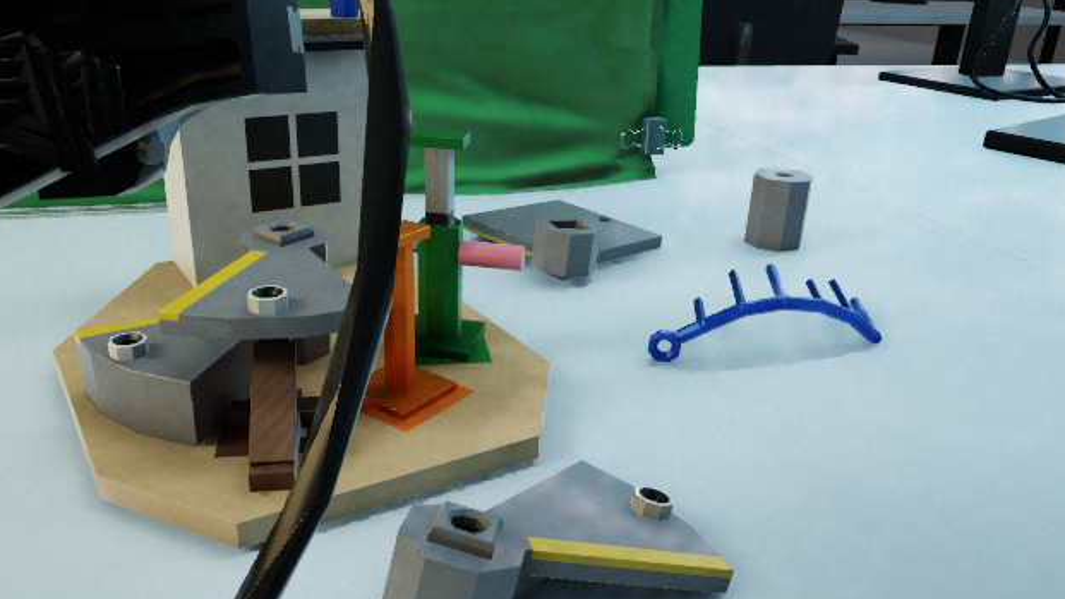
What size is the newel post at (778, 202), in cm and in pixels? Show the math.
Actual size: about 5.9 cm
Edge pixels: (772, 250), (784, 168)
Size in the image = sqrt((784 - 772)^2 + (250 - 168)^2) = 83 px
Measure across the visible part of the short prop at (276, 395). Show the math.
Actual size: about 6.0 cm
Edge pixels: (249, 490), (292, 341)
Size in the image = sqrt((292 - 249)^2 + (490 - 341)^2) = 155 px
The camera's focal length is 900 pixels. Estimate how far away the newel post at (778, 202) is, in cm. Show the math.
Distance from the camera = focal length * actual size / size in the image = 900 * 5.9 / 83 = 64.0 cm
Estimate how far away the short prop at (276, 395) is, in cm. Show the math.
Distance from the camera = focal length * actual size / size in the image = 900 * 6.0 / 155 = 34.8 cm
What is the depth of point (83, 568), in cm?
30.3
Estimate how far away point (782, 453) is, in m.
0.39
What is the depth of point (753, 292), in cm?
55.8
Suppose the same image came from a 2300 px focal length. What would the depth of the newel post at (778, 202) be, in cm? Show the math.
Distance from the camera = focal length * actual size / size in the image = 2300 * 5.9 / 83 = 163.5 cm
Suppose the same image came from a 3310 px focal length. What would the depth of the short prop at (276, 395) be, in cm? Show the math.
Distance from the camera = focal length * actual size / size in the image = 3310 * 6.0 / 155 = 128.1 cm
